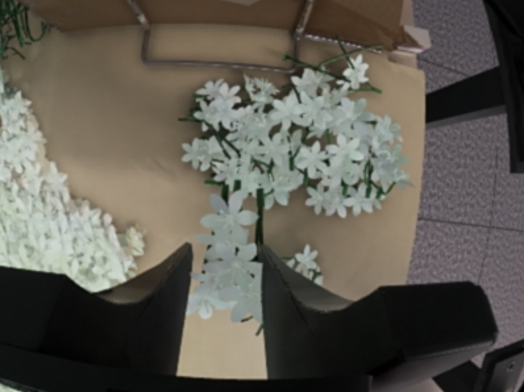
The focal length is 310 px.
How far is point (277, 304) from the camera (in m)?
0.102
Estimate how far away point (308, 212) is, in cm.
27.4
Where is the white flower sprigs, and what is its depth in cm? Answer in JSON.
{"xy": [248, 296], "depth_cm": 14.0}
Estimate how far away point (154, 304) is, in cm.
8.3
